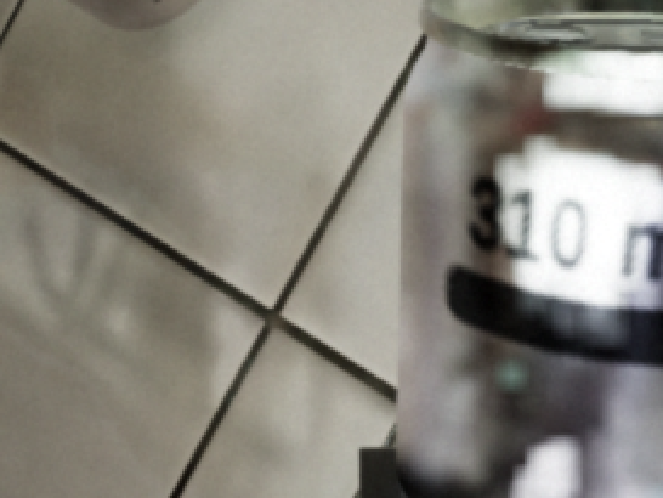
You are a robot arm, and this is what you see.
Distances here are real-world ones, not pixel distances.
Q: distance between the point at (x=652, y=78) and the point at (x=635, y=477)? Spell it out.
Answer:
Forty-two millimetres.
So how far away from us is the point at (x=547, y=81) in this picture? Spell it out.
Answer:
One hundred twelve millimetres.
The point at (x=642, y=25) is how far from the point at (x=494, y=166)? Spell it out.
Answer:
Thirty-four millimetres.
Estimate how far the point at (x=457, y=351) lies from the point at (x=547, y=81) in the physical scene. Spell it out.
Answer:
Thirty-two millimetres.
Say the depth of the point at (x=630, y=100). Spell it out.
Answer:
One hundred nine millimetres.
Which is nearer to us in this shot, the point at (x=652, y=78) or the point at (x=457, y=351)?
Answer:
The point at (x=652, y=78).
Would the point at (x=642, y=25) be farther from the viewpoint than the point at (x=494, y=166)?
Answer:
Yes.
